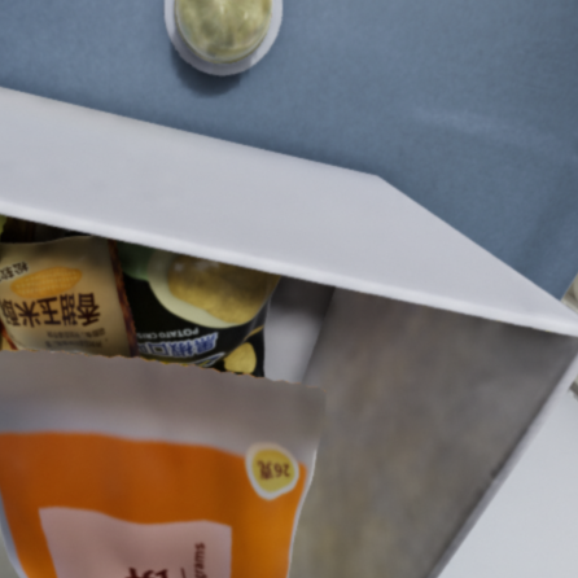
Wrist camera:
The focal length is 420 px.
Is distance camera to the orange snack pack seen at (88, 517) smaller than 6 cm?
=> No.
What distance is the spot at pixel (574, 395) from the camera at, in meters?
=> About 0.716 m.
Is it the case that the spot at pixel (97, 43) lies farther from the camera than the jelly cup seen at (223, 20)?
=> Yes.
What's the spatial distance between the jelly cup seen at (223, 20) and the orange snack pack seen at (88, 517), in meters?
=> About 0.144 m.
